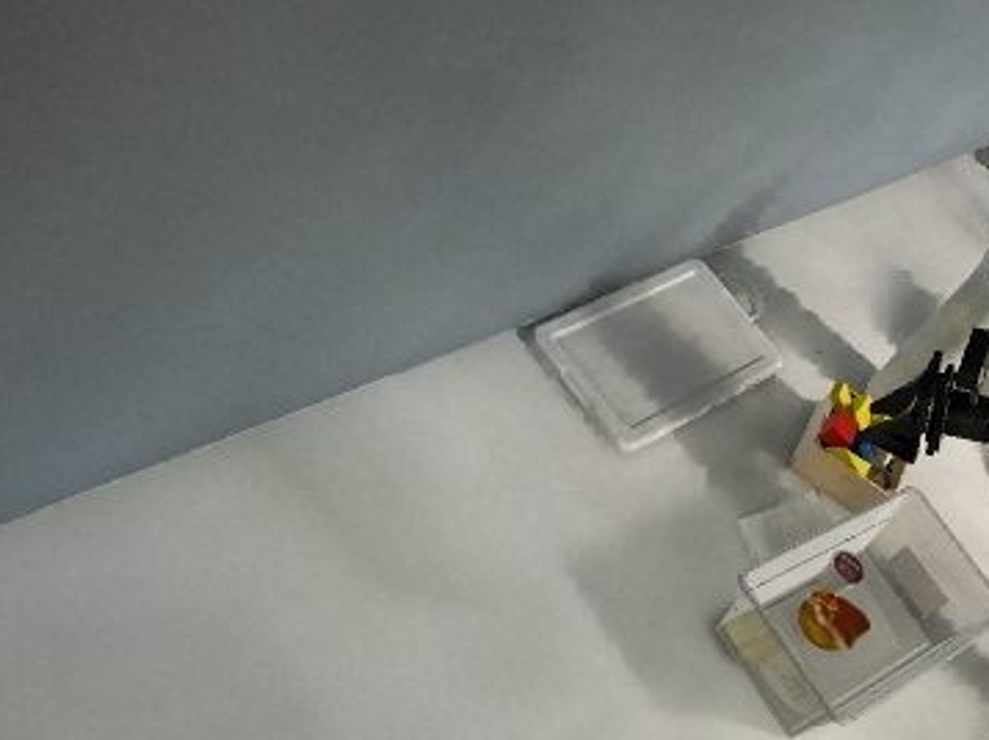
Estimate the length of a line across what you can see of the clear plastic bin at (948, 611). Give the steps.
Actual size ≈ 20.4 cm
Opposite edges: (806, 536), (907, 687)
Size in pixels = √((907 − 806)² + (687 − 536)²) = 182 px
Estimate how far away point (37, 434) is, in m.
1.240
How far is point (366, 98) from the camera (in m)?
1.123
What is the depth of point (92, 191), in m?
1.004
